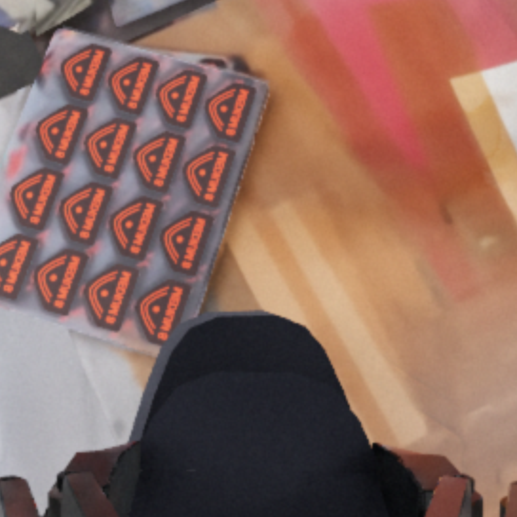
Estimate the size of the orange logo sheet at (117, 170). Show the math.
Physical size ~ 17.9 cm
Endpoints: (66, 328), (157, 49)
Size in the image = sqrt((157 - 66)**2 + (328 - 49)**2) = 293 px
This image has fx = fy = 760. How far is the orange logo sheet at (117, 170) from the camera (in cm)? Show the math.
Distance = focal length * physical size / size in the image = 760 * 17.9 / 293 = 46.4 cm
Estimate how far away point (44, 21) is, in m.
0.588
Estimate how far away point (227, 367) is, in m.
0.311
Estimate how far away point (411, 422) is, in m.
0.419
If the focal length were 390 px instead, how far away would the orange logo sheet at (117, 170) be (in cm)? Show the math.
Distance = focal length * physical size / size in the image = 390 * 17.9 / 293 = 23.8 cm
